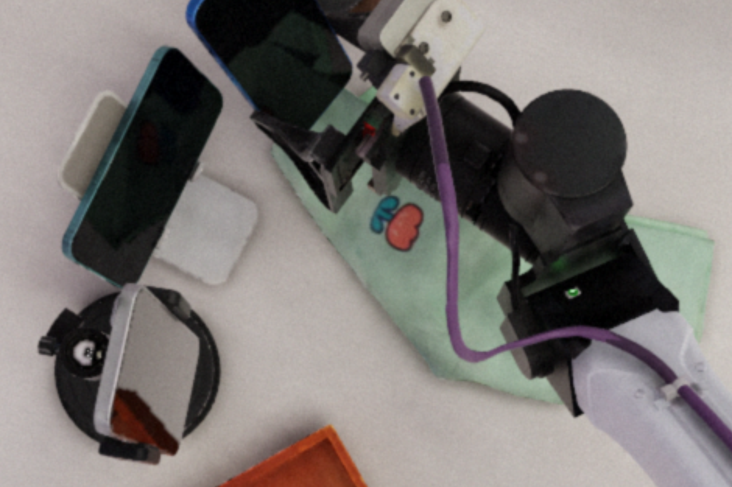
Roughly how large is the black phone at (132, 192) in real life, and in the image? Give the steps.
True size ≈ 14.7 cm
Endpoints: (93, 273), (195, 65)
Apparent size = sqrt((195 - 93)^2 + (273 - 65)^2) = 232 px
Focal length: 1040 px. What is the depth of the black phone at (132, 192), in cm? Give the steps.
Distance = focal length * true size / apparent size = 1040 * 14.7 / 232 = 65.9 cm
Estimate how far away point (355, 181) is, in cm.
73.3
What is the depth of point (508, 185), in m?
0.53
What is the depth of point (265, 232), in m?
0.75
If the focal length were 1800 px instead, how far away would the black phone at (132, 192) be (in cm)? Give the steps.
Distance = focal length * true size / apparent size = 1800 * 14.7 / 232 = 114.1 cm
